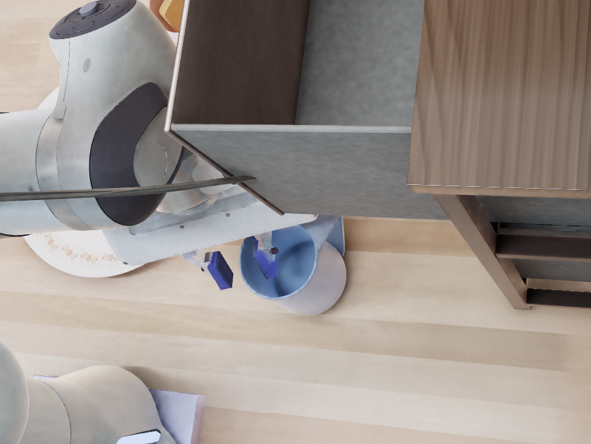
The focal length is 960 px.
point (x=515, y=181) depth estimate (centimetres): 46.3
depth of point (x=97, y=217) (centimetres): 69.1
more distant of point (x=555, y=107) / point (x=493, y=258): point (x=493, y=258)
Distance (point (x=97, y=217), point (x=555, y=107)) (centimetres): 35.5
